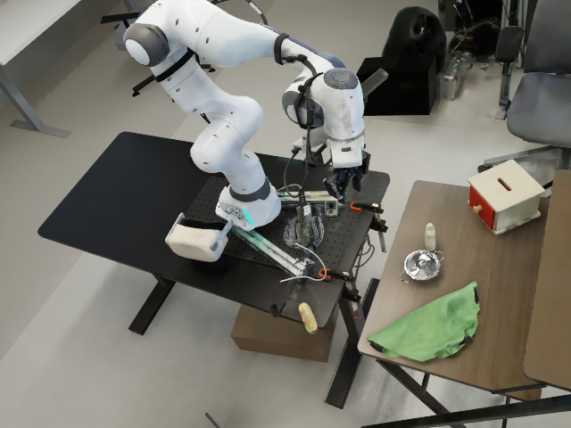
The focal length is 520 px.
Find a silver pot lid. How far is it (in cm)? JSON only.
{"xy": [416, 268], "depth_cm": 145.8}
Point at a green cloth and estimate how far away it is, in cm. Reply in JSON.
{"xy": [409, 339], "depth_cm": 136.2}
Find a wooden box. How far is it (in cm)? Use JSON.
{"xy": [500, 206], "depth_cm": 142.9}
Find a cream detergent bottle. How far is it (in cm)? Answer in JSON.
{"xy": [430, 230], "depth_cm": 146.9}
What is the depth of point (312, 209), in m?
1.707
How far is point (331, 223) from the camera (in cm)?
165.1
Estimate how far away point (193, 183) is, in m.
1.943
